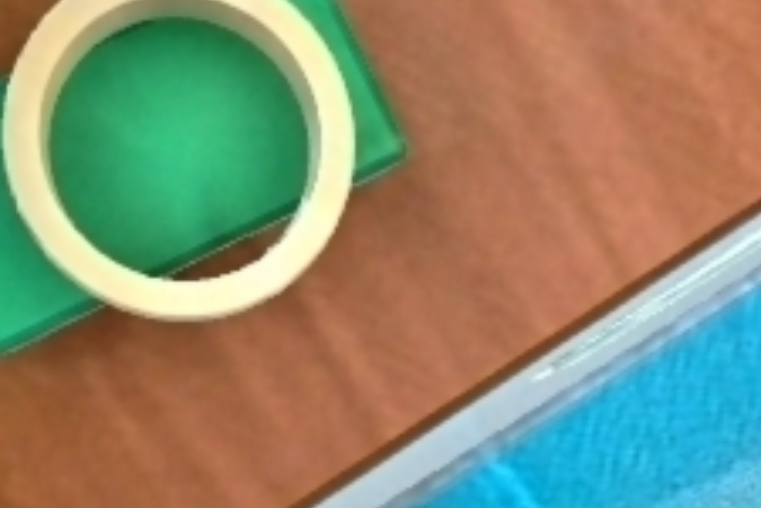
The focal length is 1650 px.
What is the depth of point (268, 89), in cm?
21.0
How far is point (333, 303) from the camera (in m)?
0.244
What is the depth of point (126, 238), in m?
0.207
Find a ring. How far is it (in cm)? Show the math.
Position in the image: (133, 289)
Edge pixels: (3, 140), (354, 140)
Size in pixels = 354 − 3 = 351 px
Physical size ≈ 4.0 cm
Distance = focal length × physical size / size in pixels = 1650 × 4.0 / 351 = 18.8 cm
